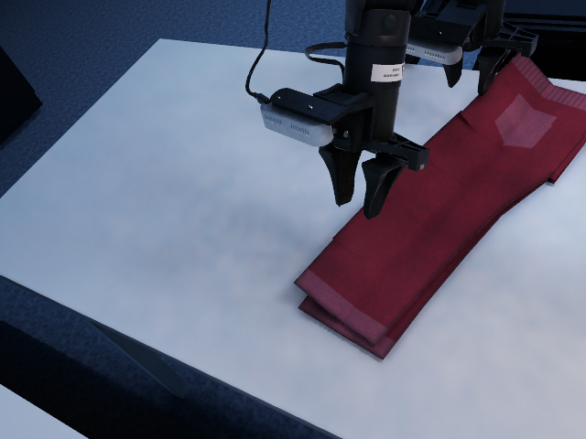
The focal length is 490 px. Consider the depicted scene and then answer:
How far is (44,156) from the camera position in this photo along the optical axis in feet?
2.908

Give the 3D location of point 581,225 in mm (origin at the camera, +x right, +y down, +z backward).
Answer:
(333, 7, -564)

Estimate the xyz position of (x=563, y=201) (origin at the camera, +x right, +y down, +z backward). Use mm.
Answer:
(326, -21, -589)

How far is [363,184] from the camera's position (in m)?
0.676

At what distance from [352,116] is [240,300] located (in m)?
0.268

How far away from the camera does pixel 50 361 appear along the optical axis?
1514 mm

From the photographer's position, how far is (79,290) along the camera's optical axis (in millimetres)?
673

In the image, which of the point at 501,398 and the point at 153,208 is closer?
the point at 501,398

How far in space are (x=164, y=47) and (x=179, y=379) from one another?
2.734 ft

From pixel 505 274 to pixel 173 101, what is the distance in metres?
0.646

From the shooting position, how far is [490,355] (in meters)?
0.498

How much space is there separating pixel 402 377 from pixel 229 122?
1.678 ft

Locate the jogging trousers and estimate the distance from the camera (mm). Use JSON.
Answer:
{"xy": [369, 289], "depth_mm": 564}

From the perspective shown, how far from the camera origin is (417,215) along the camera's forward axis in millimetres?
606

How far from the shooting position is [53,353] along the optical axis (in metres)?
1.530

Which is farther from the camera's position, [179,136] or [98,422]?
[98,422]

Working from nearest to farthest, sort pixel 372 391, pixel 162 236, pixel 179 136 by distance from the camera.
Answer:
pixel 372 391
pixel 162 236
pixel 179 136

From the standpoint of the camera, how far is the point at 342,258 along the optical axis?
580mm
